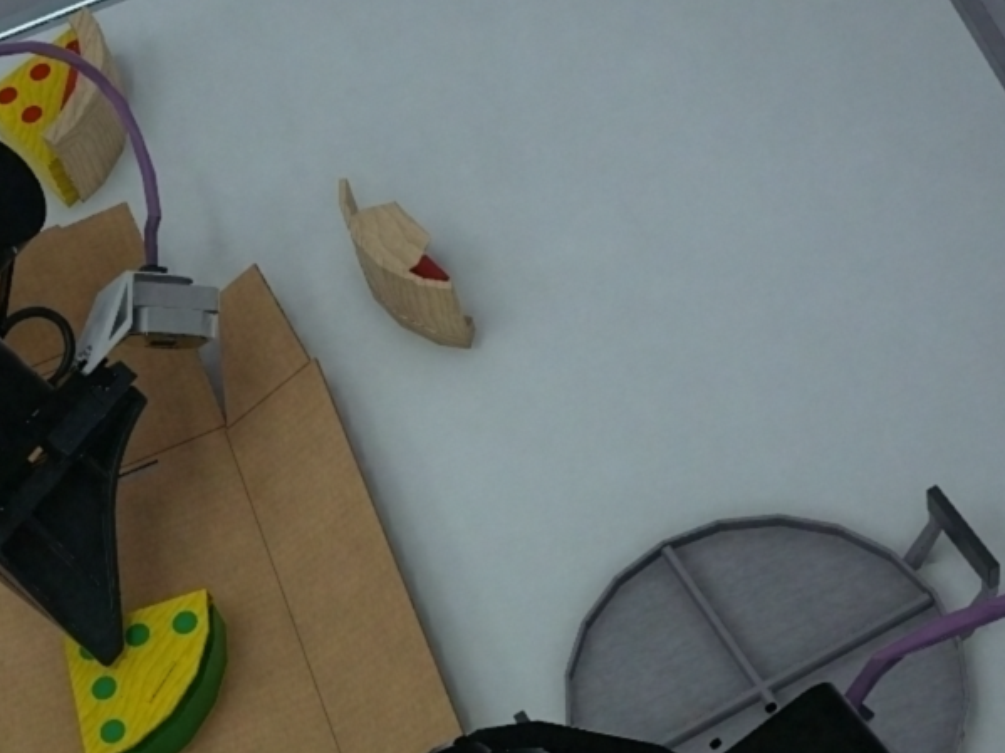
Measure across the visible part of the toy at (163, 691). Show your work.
Actual span ≈ 7.5 cm
Edge pixels: (79, 719), (228, 671)
Apparent span = √((228 - 79)² + (719 - 671)²) = 157 px
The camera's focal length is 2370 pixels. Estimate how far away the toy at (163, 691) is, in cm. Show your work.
Depth = focal length × actual span / apparent span = 2370 × 7.5 / 157 = 113.2 cm
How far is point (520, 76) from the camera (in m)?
1.230
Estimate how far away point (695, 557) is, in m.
1.059
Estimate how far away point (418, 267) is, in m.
1.168
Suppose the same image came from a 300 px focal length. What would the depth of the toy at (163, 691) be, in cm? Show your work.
Depth = focal length × actual span / apparent span = 300 × 7.5 / 157 = 14.3 cm
